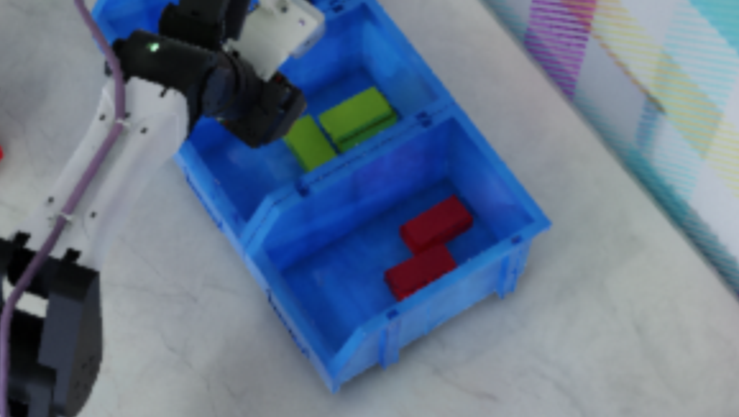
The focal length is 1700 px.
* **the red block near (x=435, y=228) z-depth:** 1.61 metres.
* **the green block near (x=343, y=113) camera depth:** 1.65 metres.
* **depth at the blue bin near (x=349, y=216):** 1.61 metres.
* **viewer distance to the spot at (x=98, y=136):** 1.25 metres.
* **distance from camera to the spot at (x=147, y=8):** 1.71 metres.
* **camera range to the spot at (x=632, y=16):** 1.57 metres.
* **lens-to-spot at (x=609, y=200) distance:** 1.66 metres.
